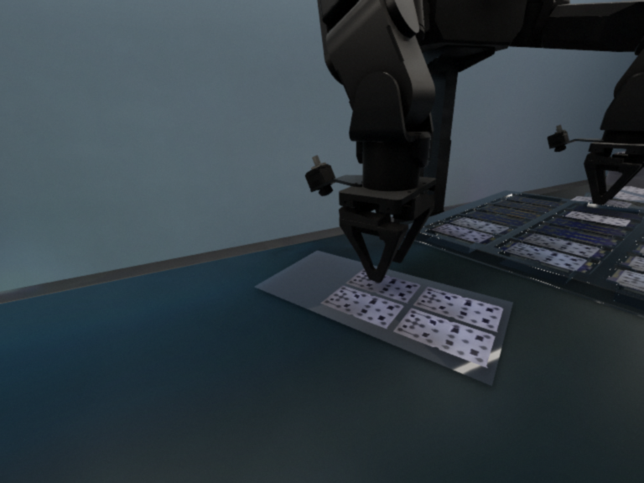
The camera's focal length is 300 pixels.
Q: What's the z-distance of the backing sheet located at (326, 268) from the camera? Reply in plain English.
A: That's 393 mm.
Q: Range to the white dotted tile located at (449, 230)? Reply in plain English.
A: 476 mm from the camera.
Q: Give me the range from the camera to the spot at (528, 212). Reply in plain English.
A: About 546 mm from the camera.
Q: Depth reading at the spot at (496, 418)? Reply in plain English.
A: About 194 mm.
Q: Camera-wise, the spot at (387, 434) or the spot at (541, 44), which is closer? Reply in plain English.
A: It looks like the spot at (387, 434) is nearer.
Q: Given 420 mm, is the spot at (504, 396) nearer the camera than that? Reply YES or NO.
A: YES
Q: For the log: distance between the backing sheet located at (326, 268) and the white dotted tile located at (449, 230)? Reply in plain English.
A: Best guess: 222 mm.
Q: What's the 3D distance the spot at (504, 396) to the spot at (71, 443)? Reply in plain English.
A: It comes to 293 mm.
